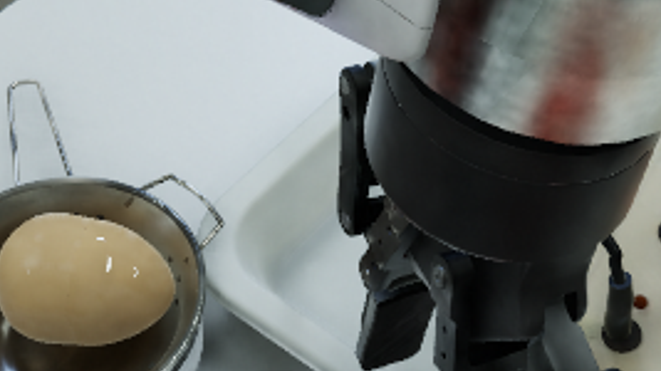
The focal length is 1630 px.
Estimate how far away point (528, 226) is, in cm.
40.0
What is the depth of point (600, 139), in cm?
37.0
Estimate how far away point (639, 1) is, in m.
0.338
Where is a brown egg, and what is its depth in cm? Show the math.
Location: (70, 302)
Edges: (80, 345), (89, 217)
Apparent size = √((89 − 80)² + (345 − 217)²) = 128 px
Real size ≈ 4.4 cm
Depth = focal length × real size ÷ apparent size = 1630 × 4.4 ÷ 128 = 56.0 cm
